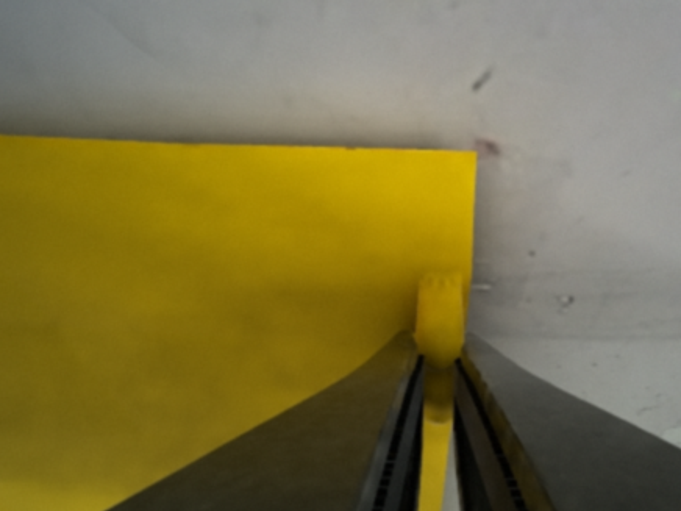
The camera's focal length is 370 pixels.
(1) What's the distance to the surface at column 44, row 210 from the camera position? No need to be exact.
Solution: 0.08 m.
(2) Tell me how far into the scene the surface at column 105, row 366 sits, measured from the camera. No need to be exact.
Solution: 0.12 m.
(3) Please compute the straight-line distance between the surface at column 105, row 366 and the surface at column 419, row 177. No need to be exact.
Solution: 0.10 m.
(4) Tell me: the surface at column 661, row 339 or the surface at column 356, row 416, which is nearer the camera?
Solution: The surface at column 356, row 416.
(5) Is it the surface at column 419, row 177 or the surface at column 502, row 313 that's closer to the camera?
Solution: The surface at column 419, row 177.
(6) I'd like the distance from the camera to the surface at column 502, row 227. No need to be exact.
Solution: 0.07 m.
